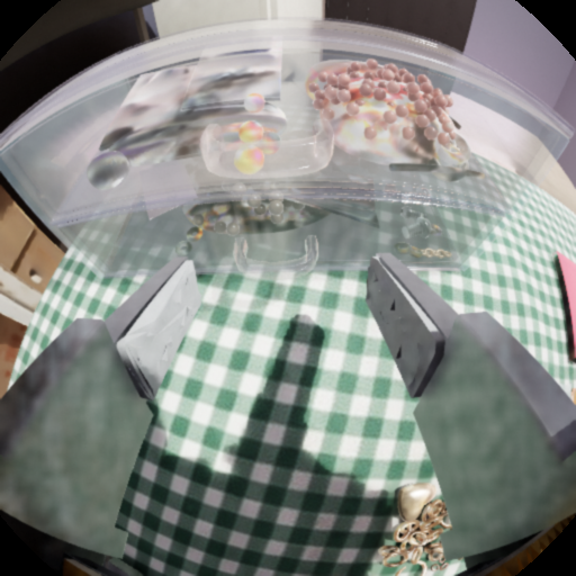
Work out how far the clear plastic box at pixel [335, 147] is from the camera's viewpoint. (in mm) approx. 57 mm
How far is the surface at [323, 309] from me, looking through this camera? (in mm) approx. 106 mm
What's the camera's distance to the surface at [232, 354]? (in mm) approx. 98 mm
Can you tell how far the surface at [158, 465] is from the camera? (in mm) approx. 75 mm
Is the camera more than 36 mm away from the surface at [286, 424]? yes
Depth reading at the surface at [318, 343]? (in mm) approx. 99 mm
What depth does the camera see the surface at [334, 361] at? (in mm) approx. 96 mm
Let me check the distance from the clear plastic box at pixel [335, 147] to the surface at [323, 309]. (in mm) approx. 67 mm
